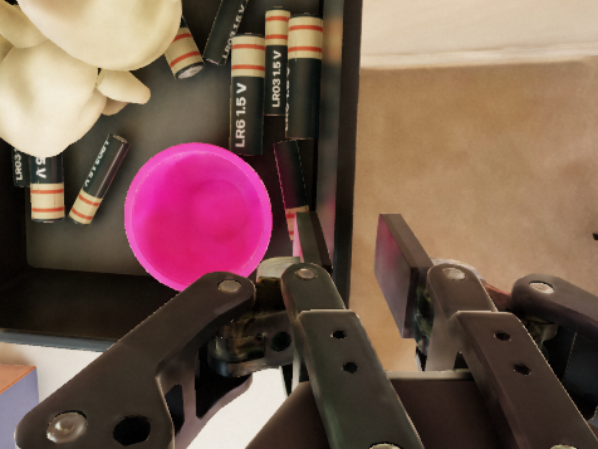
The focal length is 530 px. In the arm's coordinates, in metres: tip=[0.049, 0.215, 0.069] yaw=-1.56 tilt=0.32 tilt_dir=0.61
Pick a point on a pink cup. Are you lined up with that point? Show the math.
Pink cup: pixel (192, 211)
Spot straight below the gripper: (345, 235)
Gap right in the picture ≈ -0.068 m
Gap up in the picture ≈ -0.001 m
Picture right, in the arm's axes = (cos(yaw), sin(yaw)) = (cos(-1.56), sin(-1.56)) = (0.011, -1.000)
Picture up, in the arm's axes = (-sin(yaw), cos(yaw)) = (1.000, 0.011)
Move = gap right × picture right + gap up × picture up = -0.068 × (0.011, -1.000) + (-0.001) × (1.000, 0.011) = (-0.002, 0.068) m
Target = tip + move = (0.049, 0.215) + (-0.002, 0.068) = (0.047, 0.283) m
Length of the move = √((-0.002)² + 0.068²) = 0.068 m
Lined up (within 0.02 m)? 0.068 ≥ 0.02, so no
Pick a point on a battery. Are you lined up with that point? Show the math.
Battery: pixel (299, 39)
Spot straight below the gripper: (345, 235)
Gap right in the picture ≈ -0.021 m
Gap up in the picture ≈ 0.071 m
Picture right, in the arm's axes = (cos(yaw), sin(yaw)) = (cos(-1.56), sin(-1.56)) = (0.011, -1.000)
Picture up, in the arm's axes = (-sin(yaw), cos(yaw)) = (1.000, 0.011)
Move = gap right × picture right + gap up × picture up = -0.021 × (0.011, -1.000) + 0.071 × (1.000, 0.011) = (0.071, 0.022) m
Target = tip + move = (0.049, 0.215) + (0.071, 0.022) = (0.120, 0.237) m
Length of the move = √(0.071² + 0.022²) = 0.074 m
Lined up (within 0.02 m)? 0.074 ≥ 0.02, so no
